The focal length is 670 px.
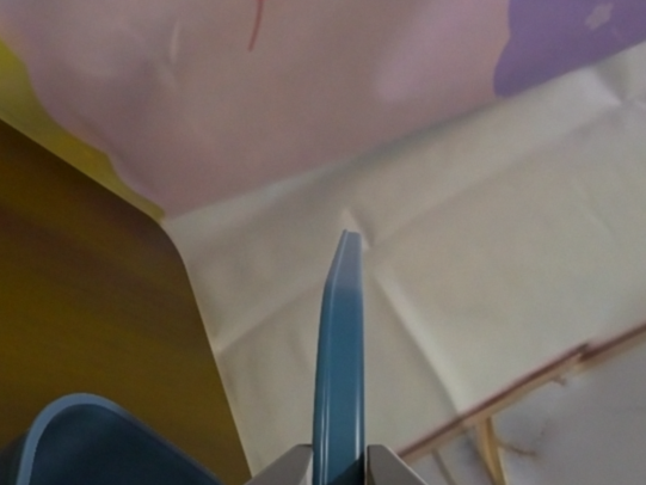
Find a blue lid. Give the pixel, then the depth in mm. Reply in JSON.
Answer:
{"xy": [334, 421], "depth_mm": 100}

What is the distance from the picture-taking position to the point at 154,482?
1.123 ft

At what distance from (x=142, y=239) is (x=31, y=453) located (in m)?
0.364

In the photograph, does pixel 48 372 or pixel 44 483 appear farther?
pixel 48 372

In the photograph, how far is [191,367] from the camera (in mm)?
557

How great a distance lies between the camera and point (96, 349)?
17.58 inches

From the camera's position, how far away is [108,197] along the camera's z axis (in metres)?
0.580

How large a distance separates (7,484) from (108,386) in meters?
0.192

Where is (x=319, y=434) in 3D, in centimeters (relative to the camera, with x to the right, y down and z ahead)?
(0.0, 2.8, 9.7)

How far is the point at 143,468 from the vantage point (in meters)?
0.335

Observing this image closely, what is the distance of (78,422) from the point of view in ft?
0.994

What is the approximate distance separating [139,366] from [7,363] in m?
0.126

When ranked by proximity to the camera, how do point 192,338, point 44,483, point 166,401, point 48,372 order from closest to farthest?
point 44,483, point 48,372, point 166,401, point 192,338

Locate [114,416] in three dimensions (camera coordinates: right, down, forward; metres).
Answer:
(-0.094, 0.078, 0.309)

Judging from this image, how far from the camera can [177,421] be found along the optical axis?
49.2 cm

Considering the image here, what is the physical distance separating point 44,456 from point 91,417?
0.102 feet

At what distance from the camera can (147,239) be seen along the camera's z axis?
23.98 inches
